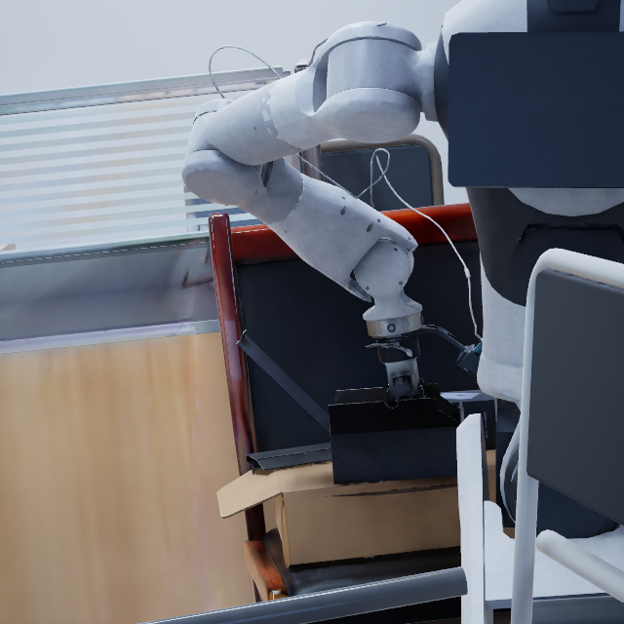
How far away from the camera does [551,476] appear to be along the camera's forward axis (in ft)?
7.215

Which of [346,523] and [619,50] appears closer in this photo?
[619,50]

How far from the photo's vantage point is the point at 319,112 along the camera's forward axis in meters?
2.861

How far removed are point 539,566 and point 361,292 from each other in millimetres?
694

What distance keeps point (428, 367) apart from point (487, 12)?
35.52 inches

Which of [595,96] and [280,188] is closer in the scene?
[595,96]

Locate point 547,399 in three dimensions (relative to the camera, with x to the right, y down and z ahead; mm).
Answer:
(217, 80, 2212)

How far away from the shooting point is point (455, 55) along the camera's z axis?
2673mm

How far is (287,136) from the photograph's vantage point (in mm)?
2937

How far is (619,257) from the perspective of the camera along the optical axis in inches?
108.93

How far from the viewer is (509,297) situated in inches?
110.83

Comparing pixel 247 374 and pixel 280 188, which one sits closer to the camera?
pixel 280 188

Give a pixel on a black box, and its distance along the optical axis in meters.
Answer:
(401, 447), 3.253 meters

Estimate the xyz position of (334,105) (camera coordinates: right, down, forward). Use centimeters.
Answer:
(2.7, -24.3, 282.6)

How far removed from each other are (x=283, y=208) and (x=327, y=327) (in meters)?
0.437

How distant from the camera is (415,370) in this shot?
3.282 metres

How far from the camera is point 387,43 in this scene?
2833mm

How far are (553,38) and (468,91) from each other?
0.361 feet
